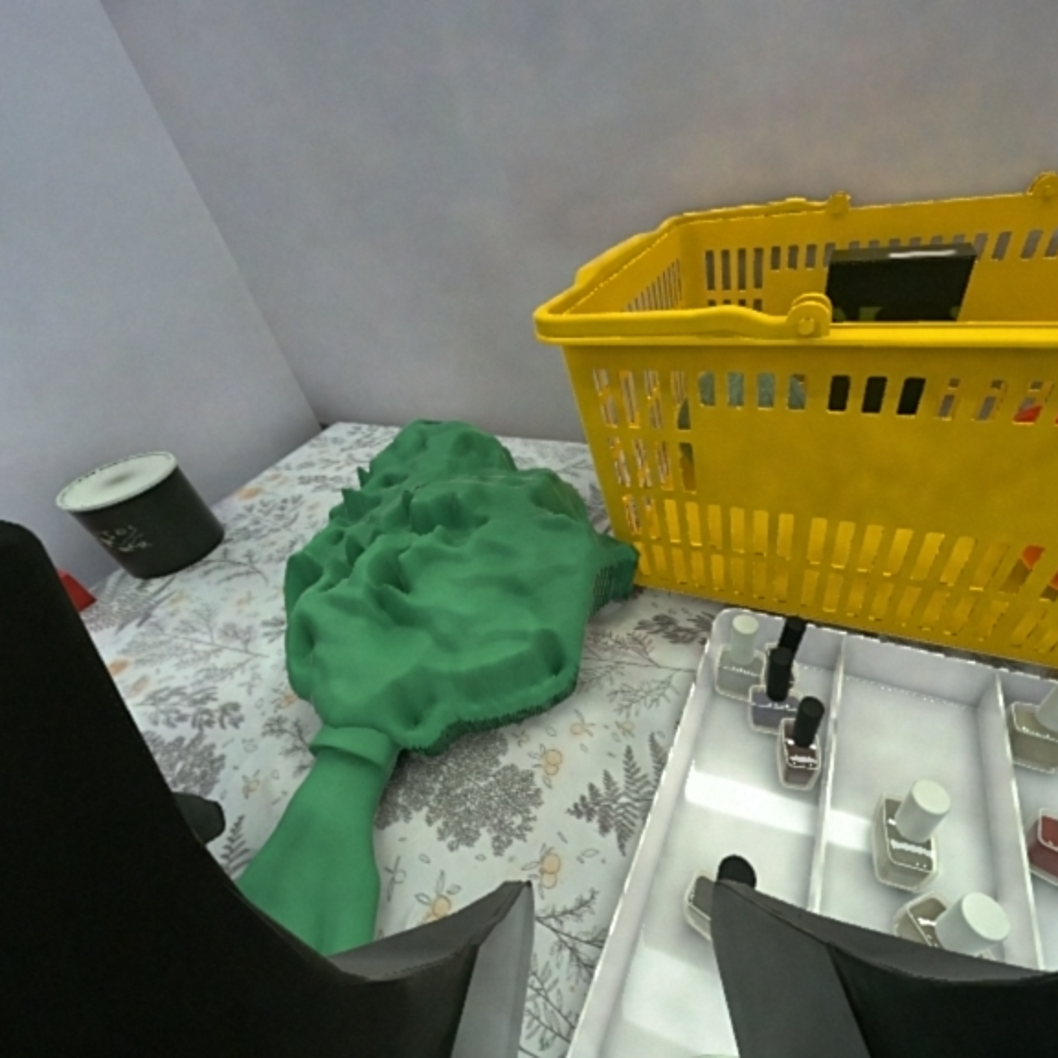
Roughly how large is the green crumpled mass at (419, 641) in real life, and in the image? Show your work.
True span ~ 26.4 cm
Edge pixels: (338, 749), (549, 468)
Apparent span = sqrt((549 - 338)**2 + (749 - 468)**2) = 351 px
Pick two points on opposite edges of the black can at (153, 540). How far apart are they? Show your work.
True span ~ 9.5 cm
Edge pixels: (134, 494), (168, 576)
Apparent span = sqrt((168 - 134)**2 + (576 - 494)**2) = 89 px
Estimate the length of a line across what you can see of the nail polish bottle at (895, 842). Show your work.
True span ~ 3.1 cm
Edge pixels: (870, 842), (938, 842)
Apparent span = 938 - 870 = 68 px
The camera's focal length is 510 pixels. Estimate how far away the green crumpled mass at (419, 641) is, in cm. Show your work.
Depth = focal length * true span / apparent span = 510 * 26.4 / 351 = 38.4 cm
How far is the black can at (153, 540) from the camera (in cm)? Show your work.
Depth = focal length * true span / apparent span = 510 * 9.5 / 89 = 54.4 cm
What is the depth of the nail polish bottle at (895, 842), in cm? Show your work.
Depth = focal length * true span / apparent span = 510 * 3.1 / 68 = 23.2 cm
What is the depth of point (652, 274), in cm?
44.3
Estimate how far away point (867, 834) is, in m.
0.27
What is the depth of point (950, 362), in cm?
23.0
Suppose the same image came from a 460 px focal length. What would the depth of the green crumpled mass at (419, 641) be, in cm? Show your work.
Depth = focal length * true span / apparent span = 460 * 26.4 / 351 = 34.6 cm
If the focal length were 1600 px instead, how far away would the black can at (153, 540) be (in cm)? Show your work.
Depth = focal length * true span / apparent span = 1600 * 9.5 / 89 = 170.8 cm
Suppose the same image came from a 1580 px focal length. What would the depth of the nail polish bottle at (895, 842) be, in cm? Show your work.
Depth = focal length * true span / apparent span = 1580 * 3.1 / 68 = 72.0 cm
